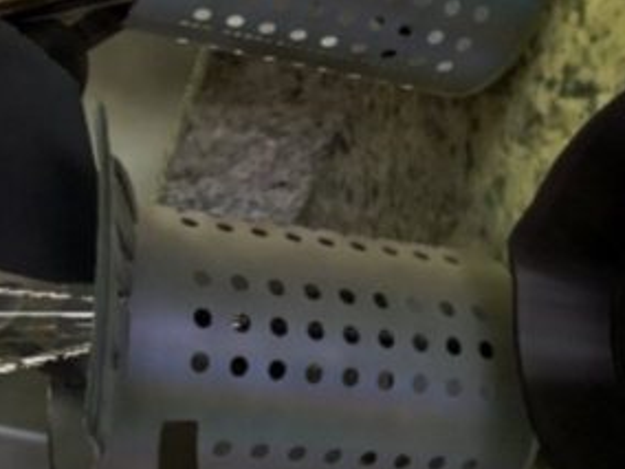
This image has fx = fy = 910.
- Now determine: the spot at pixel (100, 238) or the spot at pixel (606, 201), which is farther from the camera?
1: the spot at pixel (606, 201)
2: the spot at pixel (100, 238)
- 1
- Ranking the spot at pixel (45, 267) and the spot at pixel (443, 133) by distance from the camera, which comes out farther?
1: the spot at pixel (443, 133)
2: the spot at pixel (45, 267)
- 1
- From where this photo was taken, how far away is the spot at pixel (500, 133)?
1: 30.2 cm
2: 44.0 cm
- 2
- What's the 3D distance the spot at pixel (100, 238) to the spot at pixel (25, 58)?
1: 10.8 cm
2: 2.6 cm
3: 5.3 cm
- 1
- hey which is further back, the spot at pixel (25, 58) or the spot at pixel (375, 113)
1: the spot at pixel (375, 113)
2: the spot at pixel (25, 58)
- 1
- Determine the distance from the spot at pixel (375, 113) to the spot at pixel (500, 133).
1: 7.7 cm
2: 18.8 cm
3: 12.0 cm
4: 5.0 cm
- 3
